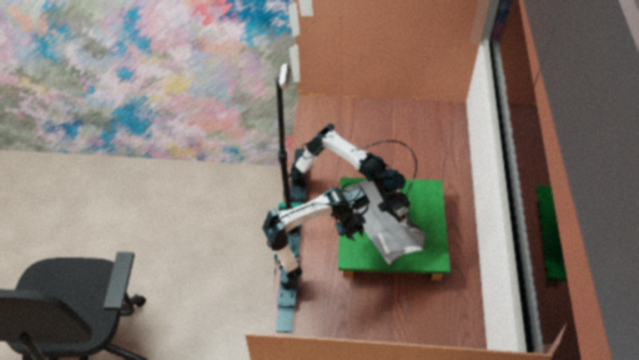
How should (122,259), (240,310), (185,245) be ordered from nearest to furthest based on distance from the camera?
(122,259) < (240,310) < (185,245)

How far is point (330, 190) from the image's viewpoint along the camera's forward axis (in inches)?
91.68

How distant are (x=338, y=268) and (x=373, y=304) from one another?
20.0 cm

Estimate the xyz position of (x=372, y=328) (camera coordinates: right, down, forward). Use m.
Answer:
(0.202, 0.565, 2.546)

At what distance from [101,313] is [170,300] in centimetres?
59.7

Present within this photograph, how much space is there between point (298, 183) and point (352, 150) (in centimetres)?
47.9

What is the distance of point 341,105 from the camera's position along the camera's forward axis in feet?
10.76

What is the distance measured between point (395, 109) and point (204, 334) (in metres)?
1.46

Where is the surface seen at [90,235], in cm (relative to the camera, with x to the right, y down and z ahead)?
(-127.1, 30.8, 370.1)

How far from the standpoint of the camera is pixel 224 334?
3.33 metres

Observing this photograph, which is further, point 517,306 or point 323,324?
point 323,324

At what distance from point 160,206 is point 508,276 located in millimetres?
2201

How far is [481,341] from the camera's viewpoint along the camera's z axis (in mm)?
2509

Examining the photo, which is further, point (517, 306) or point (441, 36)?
point (441, 36)

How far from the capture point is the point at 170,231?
12.182ft

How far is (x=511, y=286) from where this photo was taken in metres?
2.25

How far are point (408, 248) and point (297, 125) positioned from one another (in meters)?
0.90

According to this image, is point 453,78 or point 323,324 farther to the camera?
point 453,78

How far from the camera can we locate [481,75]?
2.93 m

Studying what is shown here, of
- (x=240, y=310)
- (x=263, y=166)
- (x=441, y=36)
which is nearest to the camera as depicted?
(x=441, y=36)

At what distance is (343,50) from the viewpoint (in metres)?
3.09

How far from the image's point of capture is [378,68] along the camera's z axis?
3158 mm

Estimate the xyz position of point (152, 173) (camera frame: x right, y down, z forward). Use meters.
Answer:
(-0.993, -0.041, 3.973)
